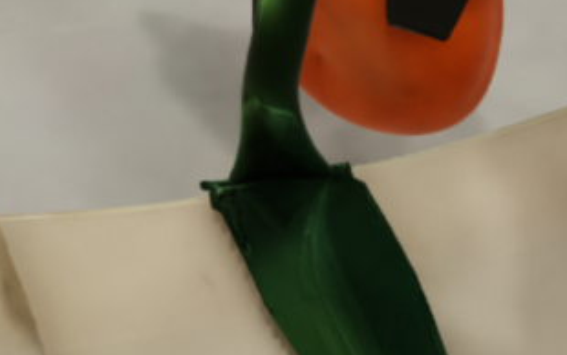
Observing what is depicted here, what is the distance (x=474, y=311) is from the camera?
355 millimetres

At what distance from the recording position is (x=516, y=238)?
0.367 m

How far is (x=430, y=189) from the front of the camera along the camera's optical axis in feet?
1.209

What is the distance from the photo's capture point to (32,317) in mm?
296

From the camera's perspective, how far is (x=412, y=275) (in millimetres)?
351

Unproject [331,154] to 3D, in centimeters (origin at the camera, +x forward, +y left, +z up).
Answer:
(54.3, -1.8, 0.9)

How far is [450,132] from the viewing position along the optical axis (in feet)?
1.808

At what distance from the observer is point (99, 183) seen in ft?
1.753

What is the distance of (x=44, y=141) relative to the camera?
55.2cm

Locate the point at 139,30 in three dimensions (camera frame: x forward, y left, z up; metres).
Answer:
(0.601, 0.060, 0.061)

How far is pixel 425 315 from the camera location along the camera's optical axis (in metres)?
0.348

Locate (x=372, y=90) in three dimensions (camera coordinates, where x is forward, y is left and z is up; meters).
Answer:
(0.460, -0.028, 0.027)
